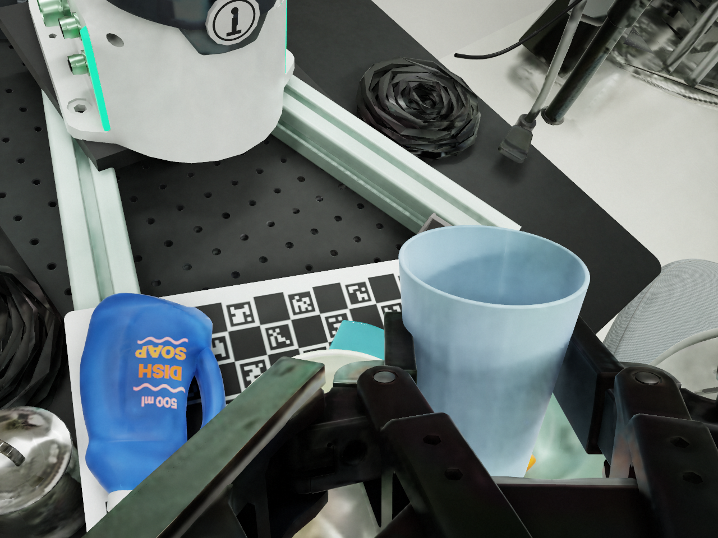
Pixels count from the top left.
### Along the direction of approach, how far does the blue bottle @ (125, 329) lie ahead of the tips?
0.123 meters

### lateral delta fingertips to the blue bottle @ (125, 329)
0.163 meters left

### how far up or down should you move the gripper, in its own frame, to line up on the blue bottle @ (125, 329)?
0.053 meters down

